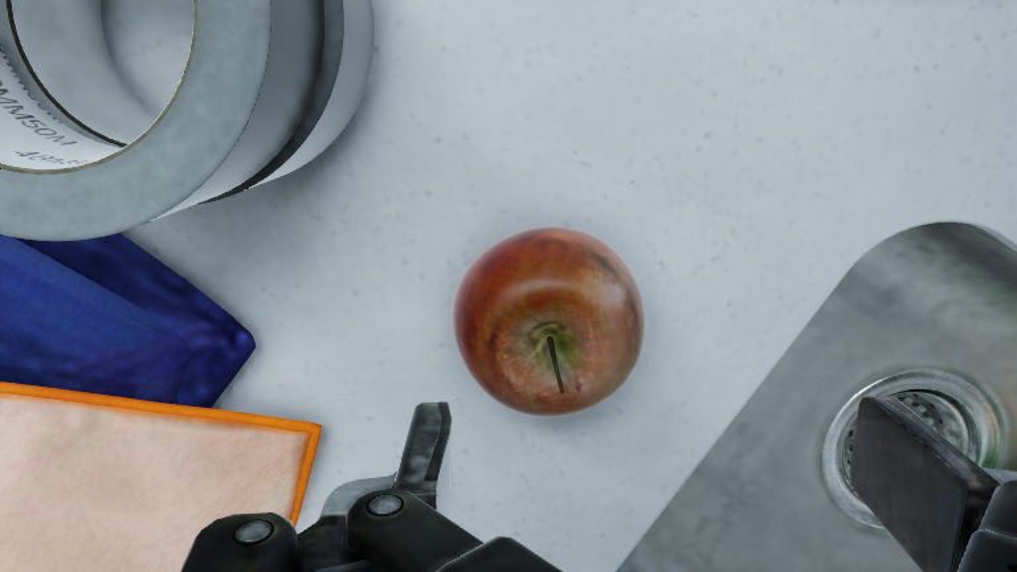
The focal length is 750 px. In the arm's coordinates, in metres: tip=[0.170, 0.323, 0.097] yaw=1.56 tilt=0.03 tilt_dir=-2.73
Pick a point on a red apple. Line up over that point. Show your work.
Red apple: at (546, 293)
Spot straight below the gripper: (605, 324)
Offset right in the image ≈ -0.019 m
Offset up in the image ≈ 0.010 m
Image right, in the arm's axes = (cos(yaw), sin(yaw)) = (cos(1.56), sin(1.56)) = (0.011, 1.000)
Image up, in the arm's axes = (-sin(yaw), cos(yaw)) = (-1.000, 0.011)
Move = offset right × image right + offset up × image up = -0.019 × (0.011, 1.000) + 0.010 × (-1.000, 0.011) = (-0.010, -0.019) m
Target = tip + move = (0.170, 0.323) + (-0.010, -0.019) = (0.160, 0.304) m
Length of the move = √((-0.010)² + (-0.019)²) = 0.021 m
Lined up to begin with (within 0.02 m)? 0.021 ≥ 0.02, so no
